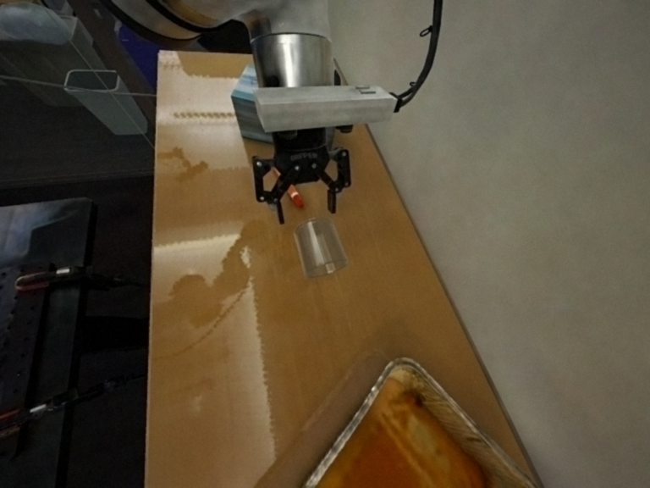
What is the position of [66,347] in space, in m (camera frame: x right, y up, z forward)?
(-0.446, -0.179, 0.331)

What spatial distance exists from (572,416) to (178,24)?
2.110ft

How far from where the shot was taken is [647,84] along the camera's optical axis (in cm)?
17.4

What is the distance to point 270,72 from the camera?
0.648ft

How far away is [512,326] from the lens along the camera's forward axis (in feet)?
1.048

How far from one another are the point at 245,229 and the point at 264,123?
0.260 meters

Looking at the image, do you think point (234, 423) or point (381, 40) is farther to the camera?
point (381, 40)

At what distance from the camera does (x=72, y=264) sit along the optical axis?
1.241 ft

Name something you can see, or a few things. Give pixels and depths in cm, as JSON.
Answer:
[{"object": "clear glass", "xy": [319, 262], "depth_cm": 30.3}]

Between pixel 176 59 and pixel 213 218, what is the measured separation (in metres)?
0.540

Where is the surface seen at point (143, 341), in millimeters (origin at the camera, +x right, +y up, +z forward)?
(-553, -298, 586)

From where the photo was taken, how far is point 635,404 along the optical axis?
215mm

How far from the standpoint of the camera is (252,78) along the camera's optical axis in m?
0.421

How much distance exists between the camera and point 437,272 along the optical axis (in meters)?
0.419

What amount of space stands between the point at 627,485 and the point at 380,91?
544 millimetres

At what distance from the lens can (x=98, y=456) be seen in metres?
0.772

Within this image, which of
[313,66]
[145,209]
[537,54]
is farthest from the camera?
[145,209]

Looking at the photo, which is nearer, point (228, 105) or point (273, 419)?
point (273, 419)
